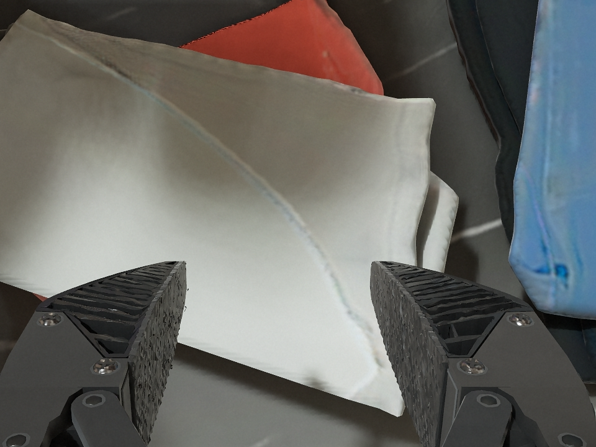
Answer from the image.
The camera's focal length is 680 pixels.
fingertip-to-surface at <594, 357> lateral offset: 0.166 m right.
the surface at <594, 357> forward distance from tips along the approach axis: 0.116 m.
lateral correction for the surface at <97, 240>: Left.
fingertips to the surface at <97, 240> along approach axis: 0.109 m.
